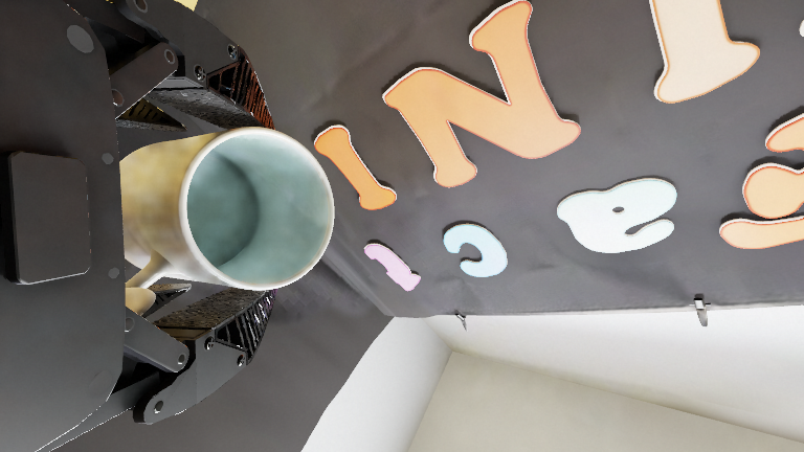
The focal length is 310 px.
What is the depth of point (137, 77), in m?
0.086
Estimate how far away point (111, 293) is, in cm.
6.6
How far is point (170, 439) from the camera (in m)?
1.177
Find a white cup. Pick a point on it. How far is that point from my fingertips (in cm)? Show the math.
Where the fingertips would meet: at (278, 208), depth ≈ 19.5 cm
White cup: at (247, 221), depth ≈ 22.7 cm
Forward = object depth − fingertip depth = 22.7 − 19.5 = 3.2 cm
Right of the fingertips ≈ -3.5 cm
Down from the fingertips ≈ 0.7 cm
Straight-line distance = √(forward² + right² + down²) = √(3.2² + (-3.5)² + 0.7²) = 4.8 cm
